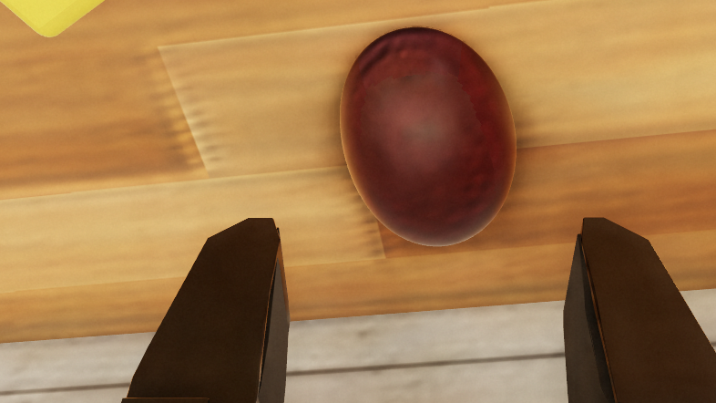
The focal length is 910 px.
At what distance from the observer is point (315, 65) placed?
162 millimetres

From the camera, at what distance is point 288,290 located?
20.5 cm

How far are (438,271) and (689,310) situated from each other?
0.253 feet

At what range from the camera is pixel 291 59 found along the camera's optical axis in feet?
0.528

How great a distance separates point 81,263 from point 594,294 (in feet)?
0.390

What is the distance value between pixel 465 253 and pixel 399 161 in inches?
1.73

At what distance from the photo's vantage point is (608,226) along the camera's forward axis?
5.53 inches

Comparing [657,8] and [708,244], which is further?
[708,244]

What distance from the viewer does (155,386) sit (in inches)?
4.72

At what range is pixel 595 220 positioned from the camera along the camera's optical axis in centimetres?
14.2

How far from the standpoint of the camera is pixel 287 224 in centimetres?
19.0

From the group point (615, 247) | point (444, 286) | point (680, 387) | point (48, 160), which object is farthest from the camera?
point (444, 286)

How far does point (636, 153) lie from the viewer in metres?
0.172

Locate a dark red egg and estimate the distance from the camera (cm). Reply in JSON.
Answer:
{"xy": [428, 94], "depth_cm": 15.1}

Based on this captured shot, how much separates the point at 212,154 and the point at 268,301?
0.177 ft

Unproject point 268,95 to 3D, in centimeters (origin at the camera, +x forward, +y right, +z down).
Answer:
(16.7, -1.6, -1.9)

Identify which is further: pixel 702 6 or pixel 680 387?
pixel 702 6

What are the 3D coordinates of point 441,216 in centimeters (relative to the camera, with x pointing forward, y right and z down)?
(16.4, 1.5, 0.3)
